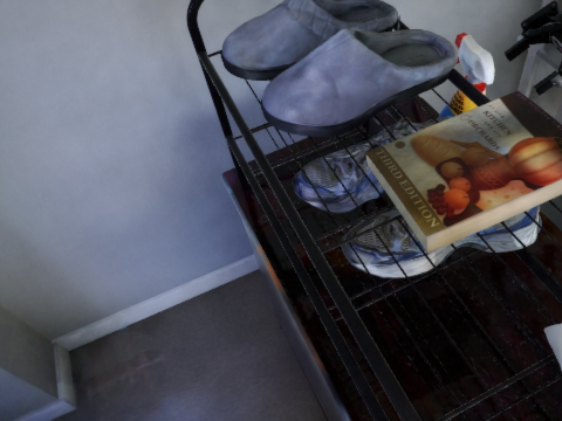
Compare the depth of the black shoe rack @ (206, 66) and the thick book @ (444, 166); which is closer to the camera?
The thick book
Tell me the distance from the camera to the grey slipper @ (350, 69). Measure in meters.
About 0.53 metres
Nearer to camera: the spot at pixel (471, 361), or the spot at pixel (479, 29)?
The spot at pixel (471, 361)
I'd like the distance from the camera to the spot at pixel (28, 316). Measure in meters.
About 1.48 metres
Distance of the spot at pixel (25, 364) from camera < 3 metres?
Yes
